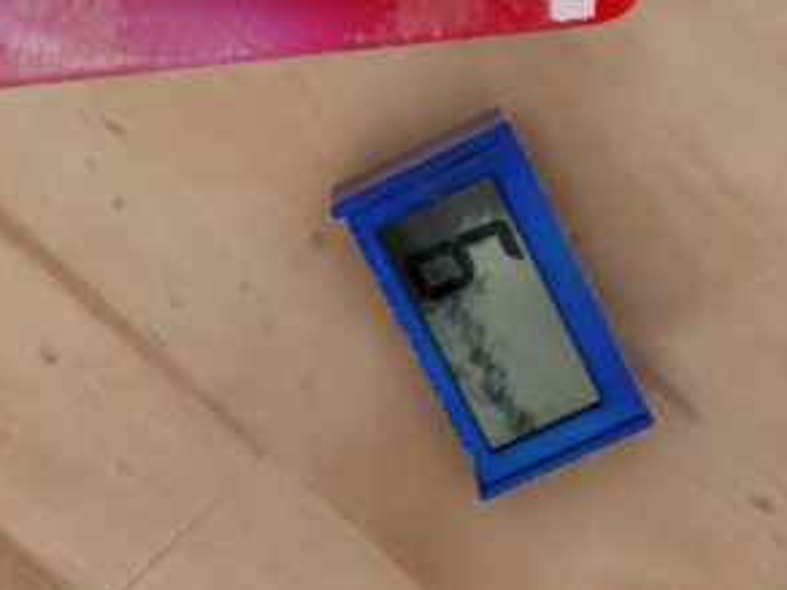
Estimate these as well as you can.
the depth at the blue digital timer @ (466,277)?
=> 257 millimetres
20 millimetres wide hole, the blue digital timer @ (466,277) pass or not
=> No
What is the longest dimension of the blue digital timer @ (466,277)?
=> 62 millimetres
